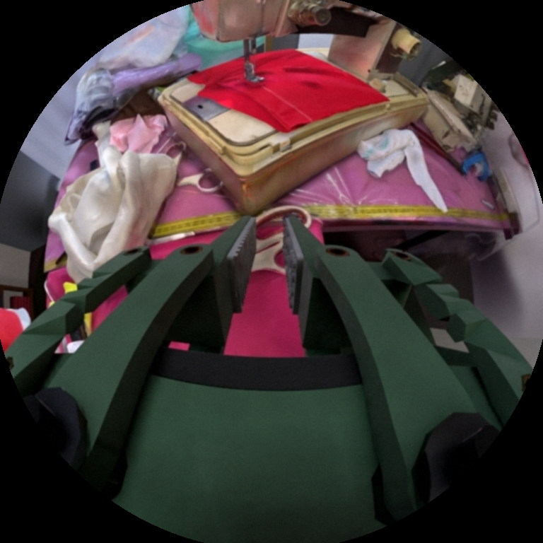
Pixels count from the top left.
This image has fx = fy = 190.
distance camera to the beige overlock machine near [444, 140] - 9.5 inches
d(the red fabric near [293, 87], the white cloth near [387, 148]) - 6.4 inches
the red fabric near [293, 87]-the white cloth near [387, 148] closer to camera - the red fabric
